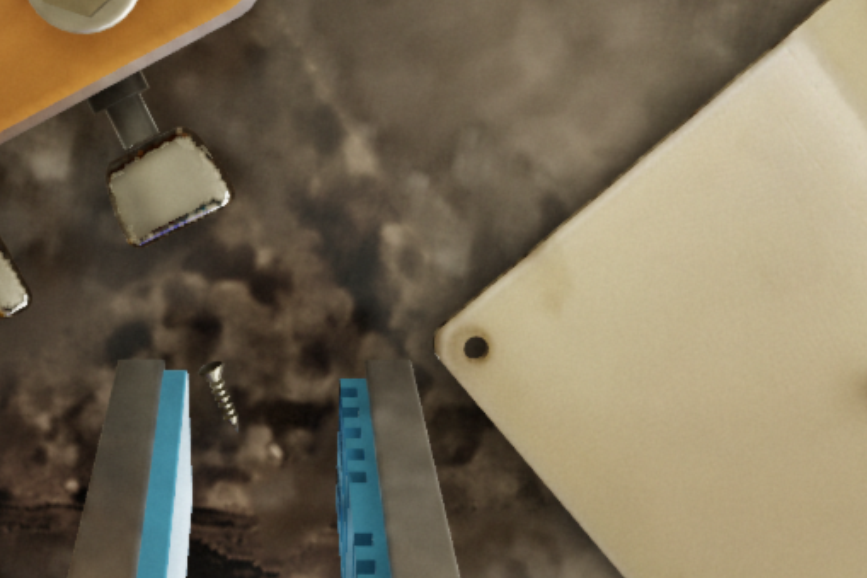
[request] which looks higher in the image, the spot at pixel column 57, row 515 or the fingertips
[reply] the fingertips
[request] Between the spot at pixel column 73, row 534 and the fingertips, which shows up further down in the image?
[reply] the spot at pixel column 73, row 534
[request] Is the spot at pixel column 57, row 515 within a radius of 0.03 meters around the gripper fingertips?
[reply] no
